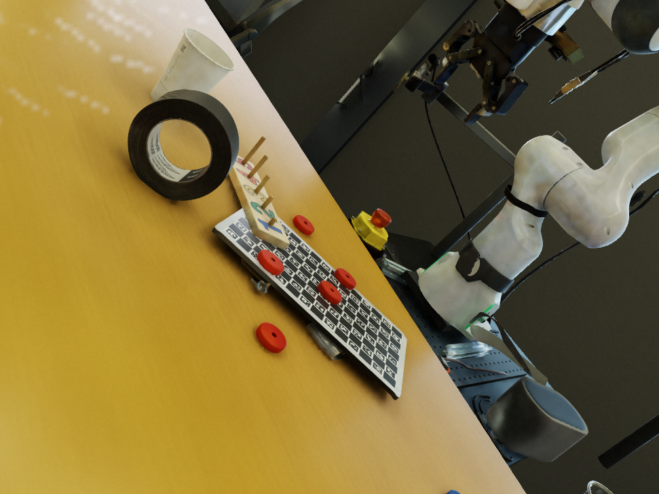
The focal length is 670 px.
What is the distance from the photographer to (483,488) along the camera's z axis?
32.65 inches

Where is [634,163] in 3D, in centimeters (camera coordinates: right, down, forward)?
(54.9, -15.1, 120.9)

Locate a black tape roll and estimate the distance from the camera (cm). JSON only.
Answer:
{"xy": [140, 147], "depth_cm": 76.9}

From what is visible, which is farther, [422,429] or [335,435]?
[422,429]

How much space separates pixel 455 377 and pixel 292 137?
0.56 m

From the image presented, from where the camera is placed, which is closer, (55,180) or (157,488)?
(157,488)

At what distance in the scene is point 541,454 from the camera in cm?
121.7

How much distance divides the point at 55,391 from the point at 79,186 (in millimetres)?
274

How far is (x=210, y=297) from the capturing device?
0.71 metres

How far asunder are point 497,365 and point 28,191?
3.565ft

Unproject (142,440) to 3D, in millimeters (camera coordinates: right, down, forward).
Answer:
(-142, 147, 507)

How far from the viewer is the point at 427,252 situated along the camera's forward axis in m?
1.76

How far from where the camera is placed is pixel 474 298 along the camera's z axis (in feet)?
4.29

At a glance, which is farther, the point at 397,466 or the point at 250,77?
the point at 250,77

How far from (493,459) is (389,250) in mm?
703

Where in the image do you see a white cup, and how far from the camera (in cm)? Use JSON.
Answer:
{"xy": [208, 64], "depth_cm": 93.8}

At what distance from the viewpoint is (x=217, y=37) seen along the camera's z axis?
1469mm

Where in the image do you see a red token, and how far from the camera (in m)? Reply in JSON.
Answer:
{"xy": [263, 332], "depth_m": 0.714}

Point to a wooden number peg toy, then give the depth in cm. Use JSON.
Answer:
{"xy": [251, 189], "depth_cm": 93.8}

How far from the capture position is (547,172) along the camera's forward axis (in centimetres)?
124.0

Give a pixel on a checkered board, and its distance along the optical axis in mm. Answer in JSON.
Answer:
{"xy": [341, 321], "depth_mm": 845}

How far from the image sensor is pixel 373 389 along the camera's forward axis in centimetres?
81.6
